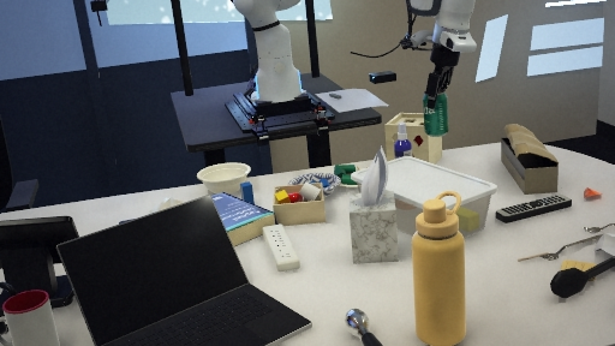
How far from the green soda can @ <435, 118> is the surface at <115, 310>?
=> Approx. 0.99 metres
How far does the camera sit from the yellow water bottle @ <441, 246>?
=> Approx. 1.15 metres
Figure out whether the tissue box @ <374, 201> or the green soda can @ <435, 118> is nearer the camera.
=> The tissue box
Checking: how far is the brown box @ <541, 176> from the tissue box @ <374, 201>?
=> Approx. 0.54 metres
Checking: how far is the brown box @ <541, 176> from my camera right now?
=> Approx. 1.80 metres
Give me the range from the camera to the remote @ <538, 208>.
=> Approx. 1.69 metres
